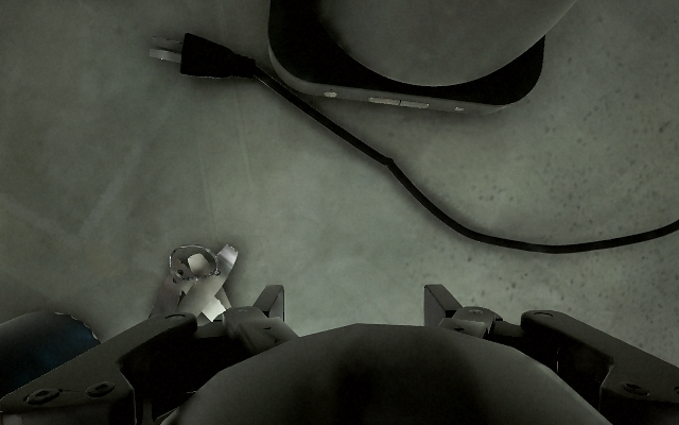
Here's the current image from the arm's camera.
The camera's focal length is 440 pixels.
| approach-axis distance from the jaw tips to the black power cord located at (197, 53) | 9 centimeters |
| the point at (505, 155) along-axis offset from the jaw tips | 14 centimeters |
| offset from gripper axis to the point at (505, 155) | right by 11 centimeters; up by 7 centimeters |
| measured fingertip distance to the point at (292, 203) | 13 centimeters |
